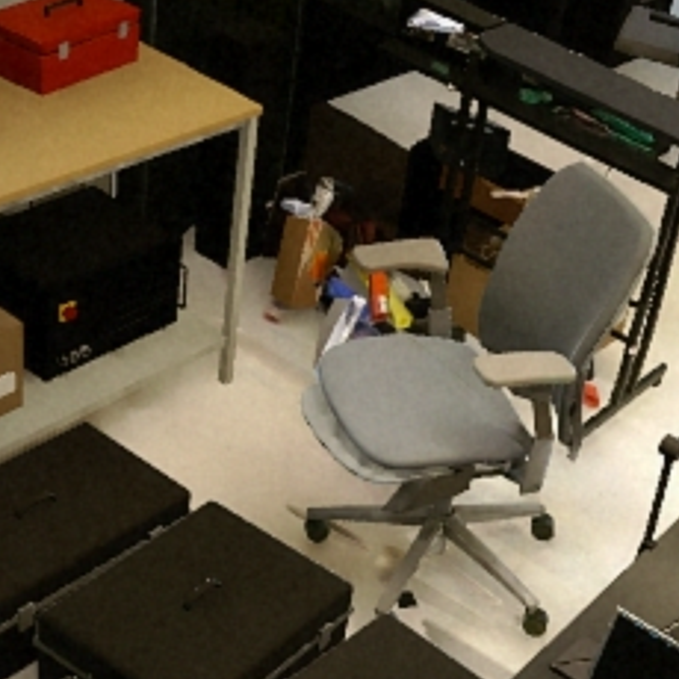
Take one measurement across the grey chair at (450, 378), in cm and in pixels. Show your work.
Real size ≈ 65.3 cm
Endpoints: (332, 345), (580, 416)
Size in pixels = √((580 - 332)² + (416 - 345)²) = 258 px
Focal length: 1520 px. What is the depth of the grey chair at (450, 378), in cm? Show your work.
Depth = focal length · real size / size in pixels = 1520 · 65.3 / 258 = 384.7 cm
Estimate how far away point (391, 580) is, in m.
3.774
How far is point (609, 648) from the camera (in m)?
2.605
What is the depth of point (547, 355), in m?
3.427
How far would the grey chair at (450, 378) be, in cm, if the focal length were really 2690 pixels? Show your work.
Depth = focal length · real size / size in pixels = 2690 · 65.3 / 258 = 680.8 cm
